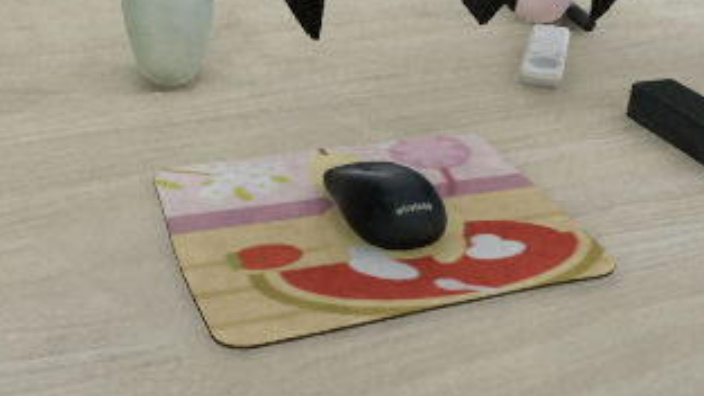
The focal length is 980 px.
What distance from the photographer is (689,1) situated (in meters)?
1.13

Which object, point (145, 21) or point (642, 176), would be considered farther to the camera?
point (145, 21)

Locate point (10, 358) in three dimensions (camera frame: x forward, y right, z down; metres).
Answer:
(0.520, -0.171, 0.080)

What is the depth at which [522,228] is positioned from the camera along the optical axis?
646 millimetres

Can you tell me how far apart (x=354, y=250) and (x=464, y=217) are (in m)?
0.09

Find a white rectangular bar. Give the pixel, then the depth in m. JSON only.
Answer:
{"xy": [547, 39], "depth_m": 0.941}

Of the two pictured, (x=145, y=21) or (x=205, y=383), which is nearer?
(x=205, y=383)

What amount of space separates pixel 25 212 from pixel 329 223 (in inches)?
7.50

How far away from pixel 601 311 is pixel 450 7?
0.55 metres

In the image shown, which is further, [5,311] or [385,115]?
[385,115]

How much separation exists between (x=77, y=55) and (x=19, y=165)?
0.20 m

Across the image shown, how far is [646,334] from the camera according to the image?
1.828ft

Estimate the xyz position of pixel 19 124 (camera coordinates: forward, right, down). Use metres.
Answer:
(0.749, -0.245, -0.055)

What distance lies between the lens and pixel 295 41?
36.76 inches

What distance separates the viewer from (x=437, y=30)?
98.6cm

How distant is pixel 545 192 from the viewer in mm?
698

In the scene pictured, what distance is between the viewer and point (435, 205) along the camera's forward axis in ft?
2.02

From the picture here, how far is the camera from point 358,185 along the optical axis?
24.77 inches
